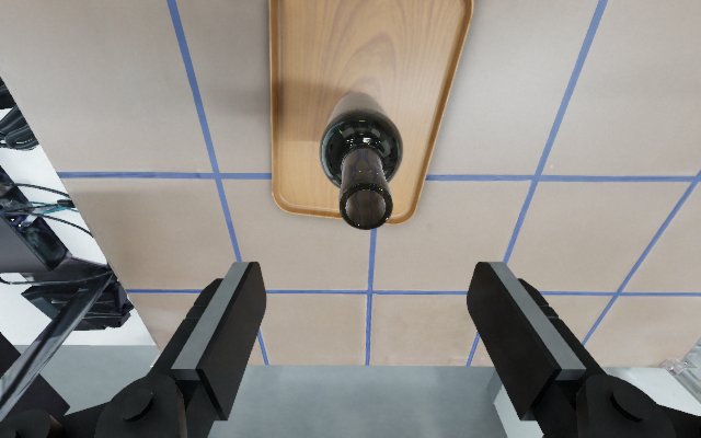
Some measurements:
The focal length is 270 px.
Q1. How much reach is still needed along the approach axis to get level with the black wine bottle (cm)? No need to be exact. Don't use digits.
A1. Twelve centimetres.

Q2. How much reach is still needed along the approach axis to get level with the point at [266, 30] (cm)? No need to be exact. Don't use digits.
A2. Thirty-one centimetres.

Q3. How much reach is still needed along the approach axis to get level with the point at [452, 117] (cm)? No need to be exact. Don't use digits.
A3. Thirty-one centimetres.

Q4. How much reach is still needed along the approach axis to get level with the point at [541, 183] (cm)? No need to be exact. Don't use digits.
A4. Thirty-one centimetres.

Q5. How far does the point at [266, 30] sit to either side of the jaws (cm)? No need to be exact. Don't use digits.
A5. Left by ten centimetres.

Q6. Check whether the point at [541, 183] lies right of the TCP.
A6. Yes.

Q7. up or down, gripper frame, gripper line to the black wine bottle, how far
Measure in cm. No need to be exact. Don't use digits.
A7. Up by one centimetre.

